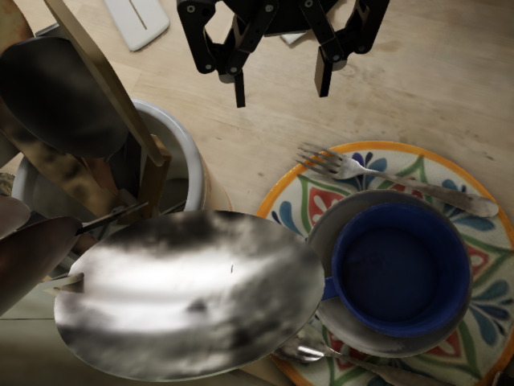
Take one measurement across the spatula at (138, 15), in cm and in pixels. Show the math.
Real size ≈ 6.3 cm
Endpoints: (117, 27), (160, 4)
Size in the image = √((160 - 117)² + (27 - 4)²) = 49 px
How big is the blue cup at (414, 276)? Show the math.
Real size ≈ 10.9 cm
Endpoints: (337, 238), (464, 301)
Size in the image = √((464 - 337)² + (301 - 238)²) = 142 px
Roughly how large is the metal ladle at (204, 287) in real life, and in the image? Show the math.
Real size ≈ 8.9 cm
Endpoints: (69, 349), (305, 241)
Size in the image = √((305 - 69)² + (349 - 241)²) = 260 px
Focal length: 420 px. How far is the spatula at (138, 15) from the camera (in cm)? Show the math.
Distance from the camera = focal length × real size / size in the image = 420 × 6.3 / 49 = 54.0 cm
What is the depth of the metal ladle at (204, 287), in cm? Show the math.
Distance from the camera = focal length × real size / size in the image = 420 × 8.9 / 260 = 14.4 cm
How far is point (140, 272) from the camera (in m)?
0.166
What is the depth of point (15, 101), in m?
0.190
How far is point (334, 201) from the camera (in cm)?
43.6
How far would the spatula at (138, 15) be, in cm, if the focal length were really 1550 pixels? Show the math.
Distance from the camera = focal length × real size / size in the image = 1550 × 6.3 / 49 = 199.3 cm
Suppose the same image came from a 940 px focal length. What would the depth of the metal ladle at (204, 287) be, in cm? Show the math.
Distance from the camera = focal length × real size / size in the image = 940 × 8.9 / 260 = 32.2 cm
